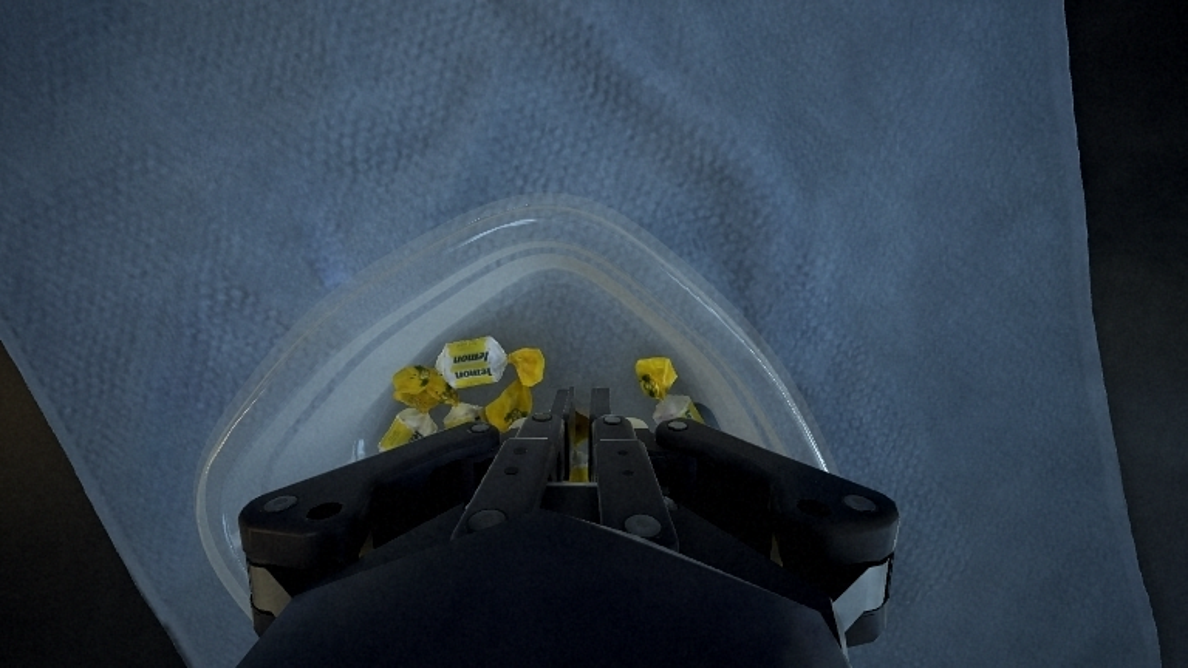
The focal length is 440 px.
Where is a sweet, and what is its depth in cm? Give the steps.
Pixel: (458, 361)
Edge pixels: (402, 368), (544, 358)
Span in pixels = sqrt((544 - 402)**2 + (368 - 358)**2) = 142 px
Real span ~ 5.0 cm
Distance from the camera = focal length * real span / span in pixels = 440 * 5.0 / 142 = 15.5 cm
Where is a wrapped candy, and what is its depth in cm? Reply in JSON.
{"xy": [658, 370], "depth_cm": 16.5}
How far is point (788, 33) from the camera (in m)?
0.15
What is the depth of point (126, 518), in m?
0.19
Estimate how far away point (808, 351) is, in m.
0.17
